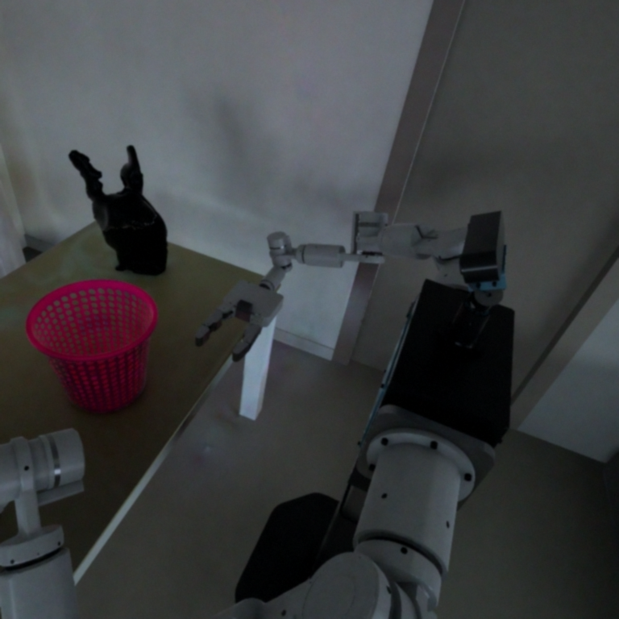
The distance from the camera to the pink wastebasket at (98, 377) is 1.0 meters.
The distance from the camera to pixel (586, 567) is 1.8 meters.
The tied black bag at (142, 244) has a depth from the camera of 1.5 meters.
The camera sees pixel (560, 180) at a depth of 1.6 meters.
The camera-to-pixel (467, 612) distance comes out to 1.6 meters.
